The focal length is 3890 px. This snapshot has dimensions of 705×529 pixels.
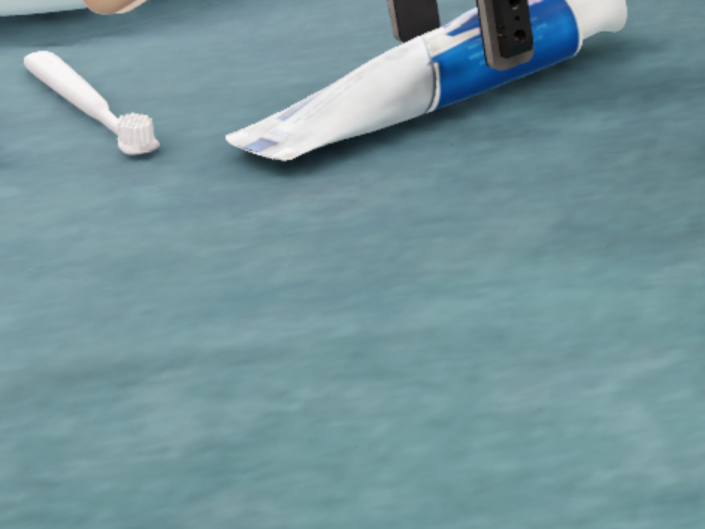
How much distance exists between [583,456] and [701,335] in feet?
0.355

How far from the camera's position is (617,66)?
1.755 metres

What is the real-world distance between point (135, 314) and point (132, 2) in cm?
13.6

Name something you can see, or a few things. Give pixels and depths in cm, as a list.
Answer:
- white toothbrush (141,141): 174.0 cm

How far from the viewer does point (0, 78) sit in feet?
6.225

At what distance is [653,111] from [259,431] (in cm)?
34.2

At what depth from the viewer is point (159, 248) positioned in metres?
1.622

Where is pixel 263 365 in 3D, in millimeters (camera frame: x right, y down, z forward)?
(-34, 38, 1476)

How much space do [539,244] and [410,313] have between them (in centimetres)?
7.7

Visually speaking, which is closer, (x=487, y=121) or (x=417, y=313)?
(x=417, y=313)

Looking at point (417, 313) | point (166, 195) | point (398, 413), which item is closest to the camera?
point (398, 413)

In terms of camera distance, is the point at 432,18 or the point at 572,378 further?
the point at 432,18

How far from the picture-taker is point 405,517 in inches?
51.99

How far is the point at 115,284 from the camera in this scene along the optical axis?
1.589 meters

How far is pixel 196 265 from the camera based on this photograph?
1595mm

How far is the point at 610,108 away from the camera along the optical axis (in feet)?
5.579

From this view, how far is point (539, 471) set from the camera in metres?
1.339

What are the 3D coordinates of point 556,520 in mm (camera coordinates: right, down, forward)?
(68, 86, 1298)
